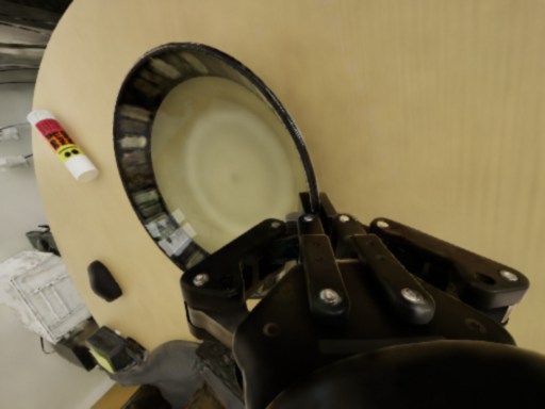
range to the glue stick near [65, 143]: 13.3 inches
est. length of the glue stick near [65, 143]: 3.3 inches
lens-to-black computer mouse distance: 18.7 inches
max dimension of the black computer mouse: 3.5 inches
